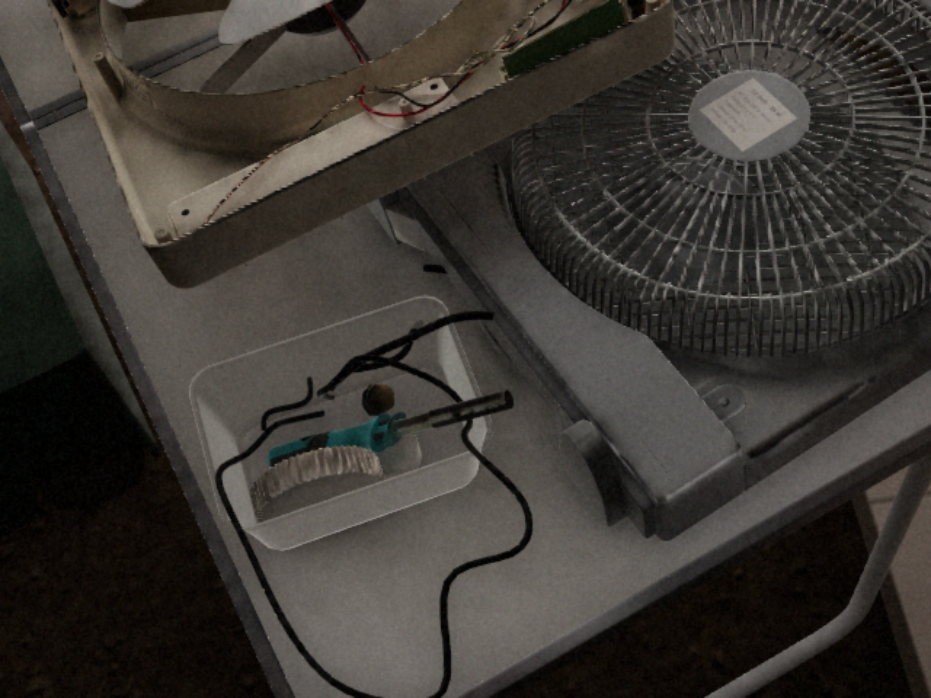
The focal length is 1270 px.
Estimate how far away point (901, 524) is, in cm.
118.0
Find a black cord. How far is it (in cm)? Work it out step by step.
Pixel: (431, 326)
Opposite edges: (372, 349), (489, 311)
Apparent size = √((489 - 372)² + (349 - 311)²) = 123 px
Physical size ≈ 8.1 cm
Depth = focal length × physical size / apparent size = 1270 × 8.1 / 123 = 83.6 cm
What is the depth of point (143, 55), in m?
1.068
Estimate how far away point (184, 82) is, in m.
1.048
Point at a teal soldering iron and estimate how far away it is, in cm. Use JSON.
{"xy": [390, 428], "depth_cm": 80.2}
